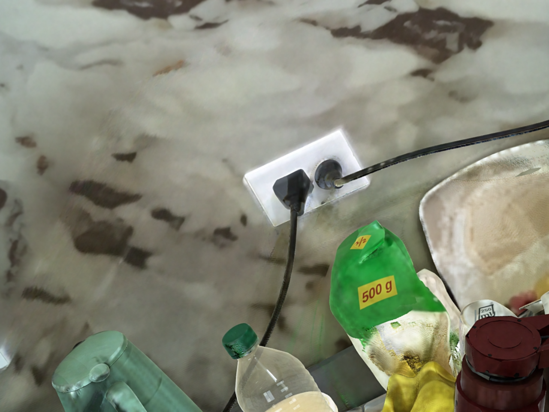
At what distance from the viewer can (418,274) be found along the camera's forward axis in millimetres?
2241

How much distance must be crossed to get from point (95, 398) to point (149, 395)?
5.8cm

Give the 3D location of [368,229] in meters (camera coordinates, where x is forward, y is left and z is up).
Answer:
(2.232, -0.102, -0.026)

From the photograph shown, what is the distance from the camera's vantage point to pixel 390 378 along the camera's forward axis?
223.5 cm

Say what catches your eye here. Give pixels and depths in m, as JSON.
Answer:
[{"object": "green-white bag", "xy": [399, 304], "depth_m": 2.197}, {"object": "black power cord", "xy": [331, 173], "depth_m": 2.200}]

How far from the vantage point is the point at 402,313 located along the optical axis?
2.193 metres

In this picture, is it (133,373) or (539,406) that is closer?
(539,406)

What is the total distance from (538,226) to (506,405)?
0.557 m

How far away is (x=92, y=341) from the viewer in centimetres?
218.2

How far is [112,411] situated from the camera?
83.75 inches

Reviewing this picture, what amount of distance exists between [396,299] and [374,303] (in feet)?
0.082

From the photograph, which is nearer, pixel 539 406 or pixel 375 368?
pixel 539 406

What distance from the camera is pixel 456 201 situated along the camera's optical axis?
225.1cm

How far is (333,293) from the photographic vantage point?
2225mm

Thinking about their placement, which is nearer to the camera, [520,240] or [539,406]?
[539,406]

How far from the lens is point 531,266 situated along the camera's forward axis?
89.16 inches

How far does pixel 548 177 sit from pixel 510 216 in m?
0.060

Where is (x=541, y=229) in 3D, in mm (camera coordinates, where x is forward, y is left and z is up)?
(2254, -294, -26)
